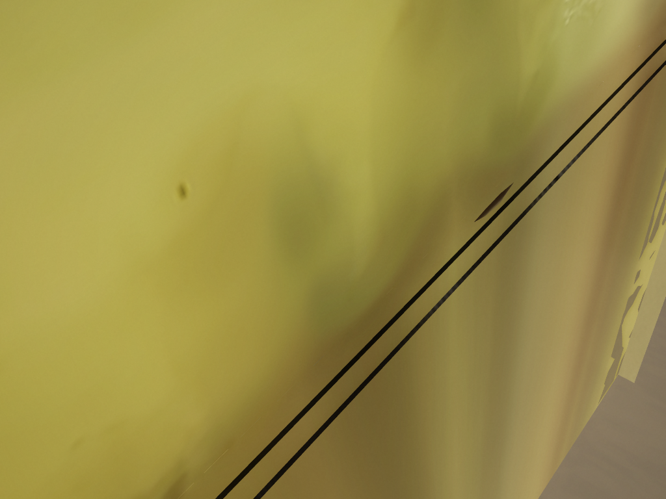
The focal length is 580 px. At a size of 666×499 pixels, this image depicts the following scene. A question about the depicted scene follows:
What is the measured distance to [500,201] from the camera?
382mm

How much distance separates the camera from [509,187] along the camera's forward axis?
384 millimetres

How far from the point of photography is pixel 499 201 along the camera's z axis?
0.380 meters

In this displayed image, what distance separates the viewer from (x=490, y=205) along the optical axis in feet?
1.222

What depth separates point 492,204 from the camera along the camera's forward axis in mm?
373
